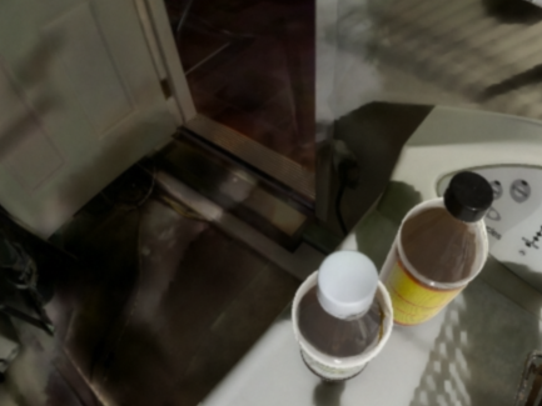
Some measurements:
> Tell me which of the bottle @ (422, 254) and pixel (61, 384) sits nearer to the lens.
The bottle @ (422, 254)
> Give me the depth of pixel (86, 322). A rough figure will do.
1.30 m
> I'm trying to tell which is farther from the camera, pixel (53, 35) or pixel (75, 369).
Pixel (75, 369)
